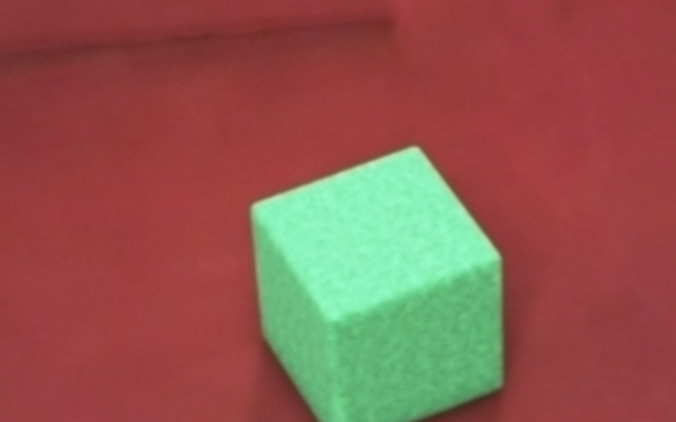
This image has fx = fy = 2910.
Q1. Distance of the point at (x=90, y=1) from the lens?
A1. about 104.3cm

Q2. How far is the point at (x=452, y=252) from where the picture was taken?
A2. about 86.0cm

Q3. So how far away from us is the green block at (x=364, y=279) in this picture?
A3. about 85.3cm

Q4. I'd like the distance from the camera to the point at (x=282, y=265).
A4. about 86.7cm

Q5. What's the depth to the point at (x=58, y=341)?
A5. about 92.0cm

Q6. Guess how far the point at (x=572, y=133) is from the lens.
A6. about 97.9cm

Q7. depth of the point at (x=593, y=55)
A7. about 100.8cm

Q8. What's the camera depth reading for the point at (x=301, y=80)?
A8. about 100.6cm

